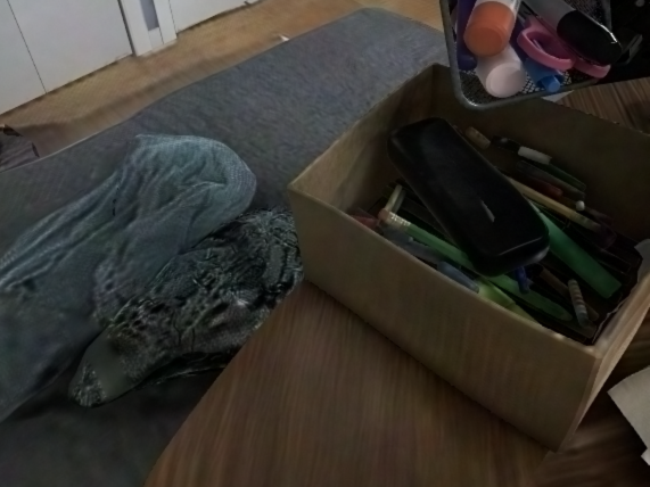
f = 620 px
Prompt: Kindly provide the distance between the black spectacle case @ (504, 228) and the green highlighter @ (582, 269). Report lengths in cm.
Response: Approximately 7.6 centimetres

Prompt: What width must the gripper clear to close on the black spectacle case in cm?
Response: Approximately 6.1 centimetres

